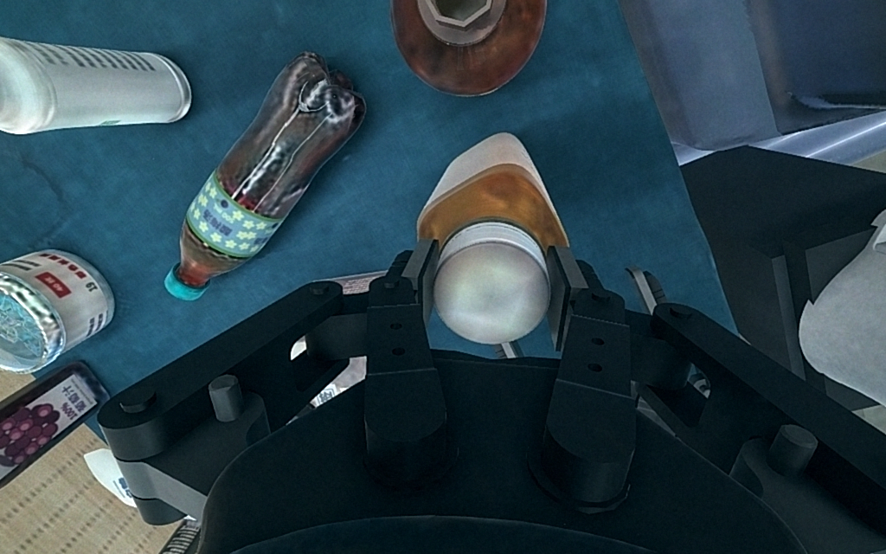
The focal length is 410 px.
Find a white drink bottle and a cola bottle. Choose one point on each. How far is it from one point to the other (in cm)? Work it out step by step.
White drink bottle: at (122, 80), depth ≈ 27.0 cm
Cola bottle: at (301, 144), depth ≈ 28.4 cm
Difference across the image ≈ 11.9 cm
Depth difference = 28.4 - 27.0 = 1.4 cm
Total distance = √(difference across the image² + depth difference²) = √(11.9² + 1.4²) = 12.0 cm
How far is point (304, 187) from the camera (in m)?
0.321
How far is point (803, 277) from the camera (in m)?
0.326
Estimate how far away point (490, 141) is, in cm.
25.6
